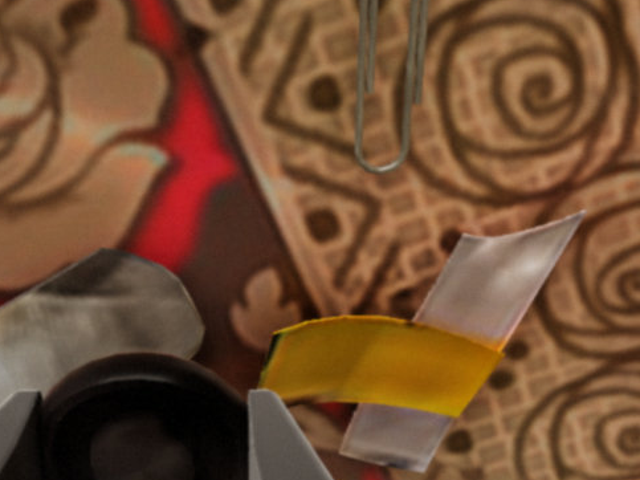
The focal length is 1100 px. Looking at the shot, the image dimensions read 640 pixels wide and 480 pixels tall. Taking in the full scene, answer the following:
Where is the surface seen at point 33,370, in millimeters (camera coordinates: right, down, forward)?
(-47, 21, 177)

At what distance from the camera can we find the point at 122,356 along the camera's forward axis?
0.118 m

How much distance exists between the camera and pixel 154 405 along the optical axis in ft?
0.394

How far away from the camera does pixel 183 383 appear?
116 mm

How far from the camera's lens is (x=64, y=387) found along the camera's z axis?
11.7 centimetres

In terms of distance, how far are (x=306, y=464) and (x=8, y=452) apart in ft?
0.095

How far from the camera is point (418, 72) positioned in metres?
0.165

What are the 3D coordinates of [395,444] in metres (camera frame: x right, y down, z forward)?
(0.014, 0.037, 0.201)

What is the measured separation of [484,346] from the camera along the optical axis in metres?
0.188

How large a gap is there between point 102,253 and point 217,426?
0.198ft

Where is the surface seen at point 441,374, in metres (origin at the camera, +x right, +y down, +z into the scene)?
(0.021, 0.023, 0.191)

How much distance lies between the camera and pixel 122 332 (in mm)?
177

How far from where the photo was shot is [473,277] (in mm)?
183

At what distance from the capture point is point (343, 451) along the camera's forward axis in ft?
0.654

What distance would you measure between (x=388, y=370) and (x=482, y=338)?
0.055ft
